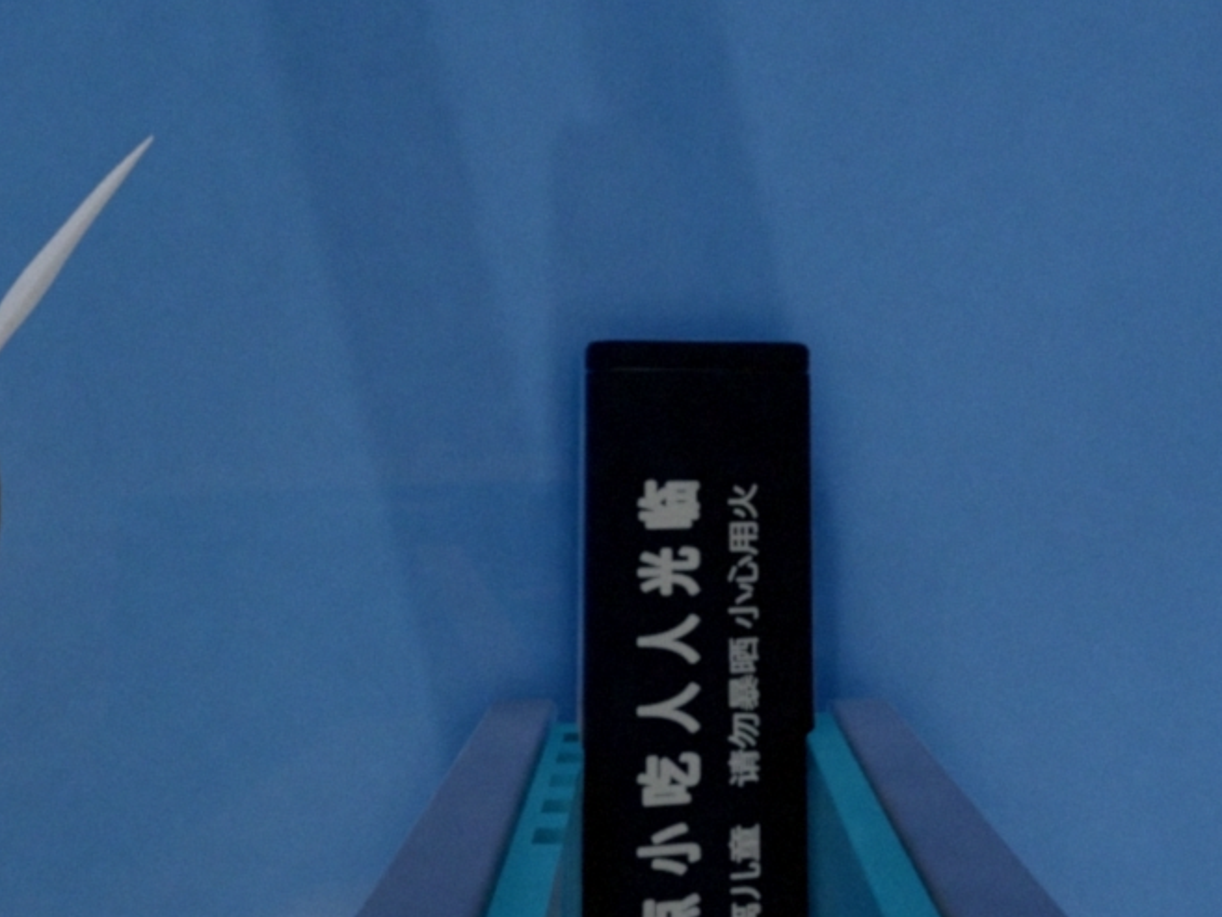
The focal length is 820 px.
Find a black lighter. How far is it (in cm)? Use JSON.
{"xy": [664, 586], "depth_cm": 6.8}
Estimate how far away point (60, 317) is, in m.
0.073
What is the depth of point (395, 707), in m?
0.075
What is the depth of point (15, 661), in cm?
7.0
